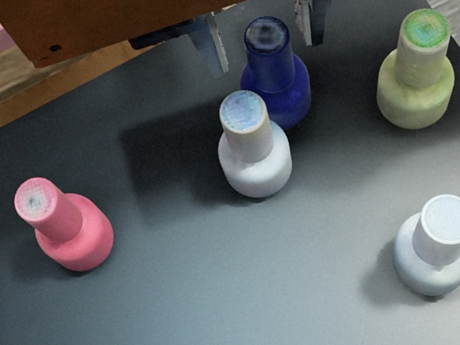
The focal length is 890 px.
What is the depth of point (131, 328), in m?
0.411
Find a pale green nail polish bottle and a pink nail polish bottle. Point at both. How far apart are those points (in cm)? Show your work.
Pale green nail polish bottle: at (423, 110), depth ≈ 38.7 cm
Pink nail polish bottle: at (86, 251), depth ≈ 40.0 cm
Gap across the image ≈ 16.0 cm
Depth gap = 40.0 - 38.7 = 1.3 cm
Total distance = sqrt(gap across the image^2 + depth gap^2) = sqrt(16.0^2 + 1.3^2) = 16.1 cm
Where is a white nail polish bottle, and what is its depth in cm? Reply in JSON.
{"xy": [239, 174], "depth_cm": 39.2}
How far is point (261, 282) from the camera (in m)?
0.404
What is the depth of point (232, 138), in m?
0.362
